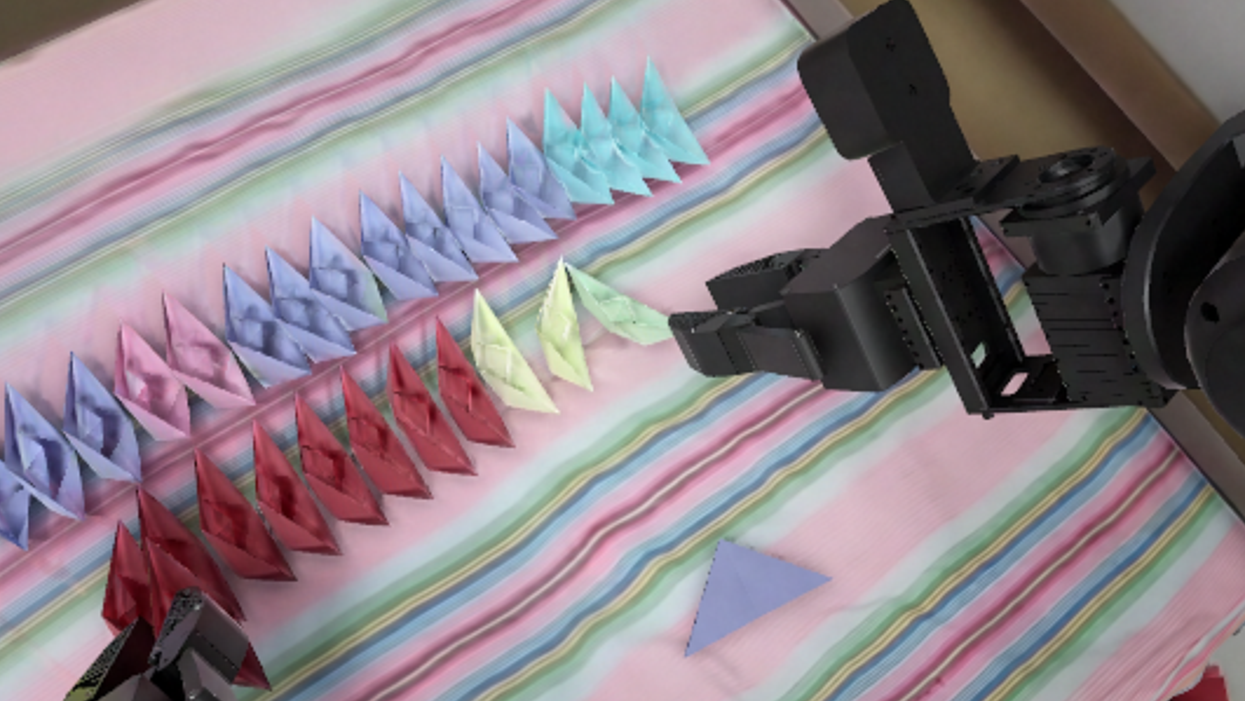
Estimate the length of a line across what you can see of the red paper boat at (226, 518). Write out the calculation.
Physical size ~ 7.2 cm
Edges: (194, 470), (268, 581)
Apparent size = sqrt((268 - 194)**2 + (581 - 470)**2) = 133 px
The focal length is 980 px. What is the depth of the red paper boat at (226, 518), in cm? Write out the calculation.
Depth = focal length * physical size / apparent size = 980 * 7.2 / 133 = 53.1 cm
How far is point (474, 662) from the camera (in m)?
0.53
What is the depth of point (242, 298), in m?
0.56
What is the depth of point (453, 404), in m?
0.56
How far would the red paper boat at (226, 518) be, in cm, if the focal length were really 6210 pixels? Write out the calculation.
Depth = focal length * physical size / apparent size = 6210 * 7.2 / 133 = 336.2 cm
